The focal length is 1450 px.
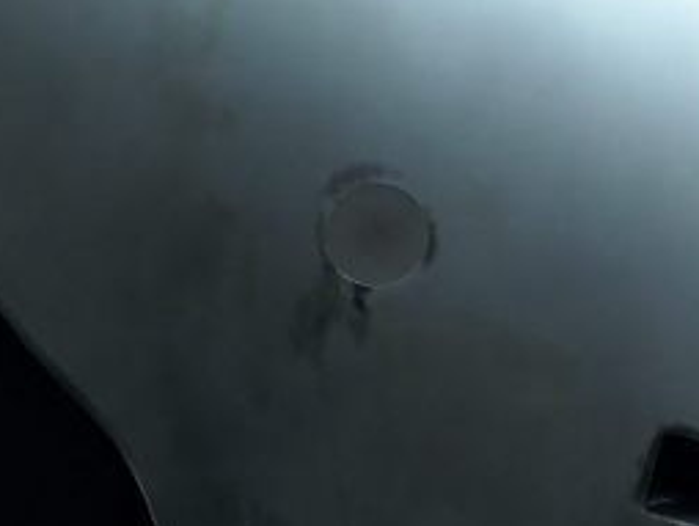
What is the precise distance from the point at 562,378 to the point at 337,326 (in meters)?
0.030

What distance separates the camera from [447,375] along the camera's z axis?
18.6 cm

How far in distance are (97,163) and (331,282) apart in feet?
0.107

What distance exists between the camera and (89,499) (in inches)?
8.30

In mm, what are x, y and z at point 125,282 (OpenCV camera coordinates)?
(-28, 2, 183)

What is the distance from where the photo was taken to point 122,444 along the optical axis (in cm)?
18.7

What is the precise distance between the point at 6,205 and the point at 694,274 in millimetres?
87

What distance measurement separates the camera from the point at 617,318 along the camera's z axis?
185 mm

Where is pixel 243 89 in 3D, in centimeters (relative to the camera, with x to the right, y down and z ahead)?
(-1.3, -2.1, 17.9)

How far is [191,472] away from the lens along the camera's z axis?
18.8 cm

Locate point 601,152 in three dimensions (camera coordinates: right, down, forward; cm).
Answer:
(3.2, -1.4, 18.1)

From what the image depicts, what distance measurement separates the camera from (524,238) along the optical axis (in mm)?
183

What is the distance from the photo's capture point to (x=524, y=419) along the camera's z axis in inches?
7.37

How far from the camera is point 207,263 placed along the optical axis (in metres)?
0.183

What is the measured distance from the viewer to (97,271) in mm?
183

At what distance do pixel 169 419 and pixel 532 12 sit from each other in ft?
0.226
